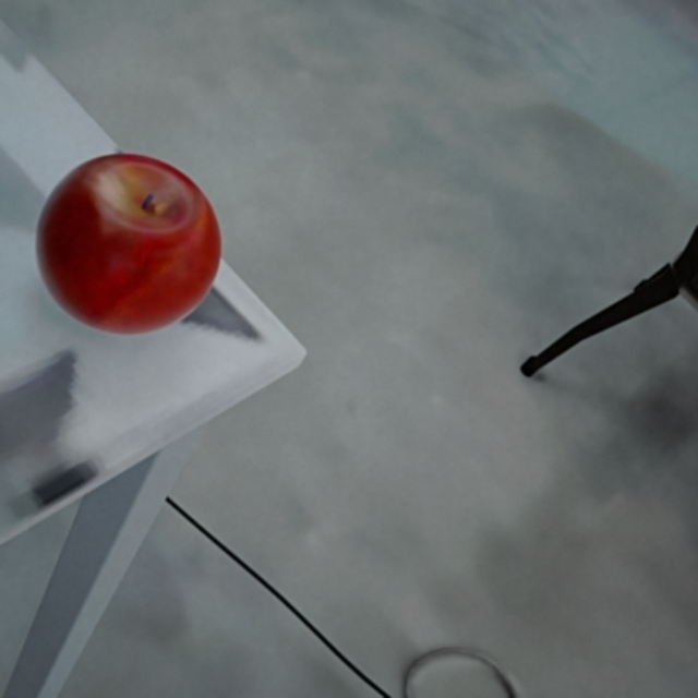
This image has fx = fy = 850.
Camera distance of point [16, 587]?
A. 108 cm
B. 215 cm
C. 152 cm
A.
Between point [325, 424] and the red apple at pixel [156, 238], which is nearer the lens?
A. the red apple at pixel [156, 238]
B. point [325, 424]
A.
I want the one farther from the camera, point [468, 539] or point [147, 675].
A. point [468, 539]
B. point [147, 675]
A.
Let me know whether point [491, 675] is farther from the camera than 70 cm.
A. Yes
B. No
A.
need distance point [388, 688] to the red apple at pixel [156, 238]
A. 100 cm
B. 24 cm
C. 12 cm
D. 49 cm
A.
